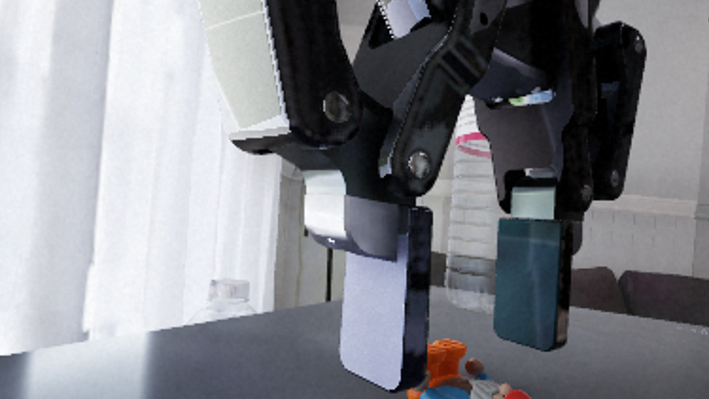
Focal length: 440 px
Operator: What distance is there between the small toy at (443, 375) and the point at (641, 46)? Answer in m.
Robot: I get 0.123 m.
Operator: How far away from the viewer does the small toy at (443, 375) sit? Answer in m.
Robot: Somewhere near 0.110 m.
Operator: What's the range from the camera to the point at (309, 36)? Answer in m.
Robot: I'd estimate 0.069 m.
Operator: Depth of the point at (641, 46) from the viewer? Answer in m.
Robot: Approximately 0.134 m.
Operator: Estimate depth: the point at (651, 373). Answer in m.
Robot: About 0.138 m from the camera.
Operator: How far does the point at (626, 220) lie from the point of view of this shot? Answer in m.
Robot: That's 1.600 m.
Operator: How much distance separates the camera from the point at (634, 329)? Answer in m.
Robot: Maybe 0.211 m.
